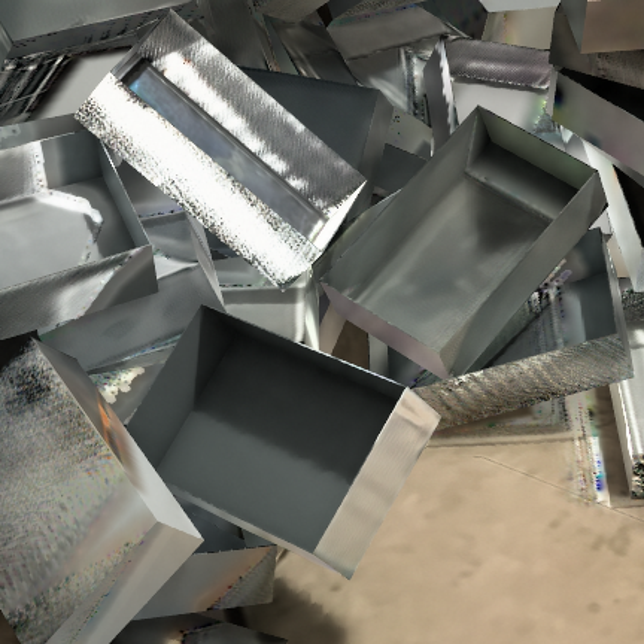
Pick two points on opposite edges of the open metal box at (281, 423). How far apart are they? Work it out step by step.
True size ~ 13.5 cm
Opposite edges: (233, 522), (318, 350)
Apparent size = sqrt((318 - 233)**2 + (522 - 350)**2) = 192 px
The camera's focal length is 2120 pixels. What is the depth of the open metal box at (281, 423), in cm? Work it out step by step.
Depth = focal length * true size / apparent size = 2120 * 13.5 / 192 = 149.1 cm
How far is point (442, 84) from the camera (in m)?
1.845
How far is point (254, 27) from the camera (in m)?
1.812
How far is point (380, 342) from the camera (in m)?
1.744
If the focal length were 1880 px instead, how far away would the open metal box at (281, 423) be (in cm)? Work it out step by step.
Depth = focal length * true size / apparent size = 1880 * 13.5 / 192 = 132.2 cm
